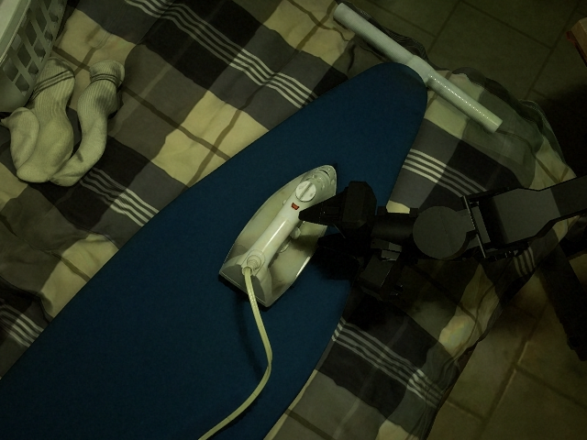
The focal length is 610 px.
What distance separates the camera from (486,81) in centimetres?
115.4

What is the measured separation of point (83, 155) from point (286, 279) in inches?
15.63

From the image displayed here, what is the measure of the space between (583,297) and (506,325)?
0.682 ft

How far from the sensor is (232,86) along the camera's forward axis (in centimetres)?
103.3

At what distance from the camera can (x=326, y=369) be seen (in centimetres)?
93.8

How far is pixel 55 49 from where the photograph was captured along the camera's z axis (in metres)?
1.081

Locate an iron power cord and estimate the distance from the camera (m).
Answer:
(252, 259), 0.810 m

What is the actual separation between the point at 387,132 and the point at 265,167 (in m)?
0.207

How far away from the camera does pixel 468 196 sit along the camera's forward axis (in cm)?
71.4

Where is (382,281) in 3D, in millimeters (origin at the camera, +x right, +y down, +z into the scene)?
(107, 75, 738)

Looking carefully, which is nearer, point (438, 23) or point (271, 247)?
point (271, 247)

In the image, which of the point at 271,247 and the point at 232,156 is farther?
the point at 232,156

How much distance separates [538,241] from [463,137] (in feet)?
0.797

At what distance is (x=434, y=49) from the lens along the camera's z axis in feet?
5.983

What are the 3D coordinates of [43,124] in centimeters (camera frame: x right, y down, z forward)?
(-41.6, -16.0, 101.9)

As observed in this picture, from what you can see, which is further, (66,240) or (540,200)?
(66,240)

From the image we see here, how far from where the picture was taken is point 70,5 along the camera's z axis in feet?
3.609

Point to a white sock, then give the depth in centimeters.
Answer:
(94, 140), 99.5 centimeters

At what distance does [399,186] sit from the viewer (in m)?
1.002
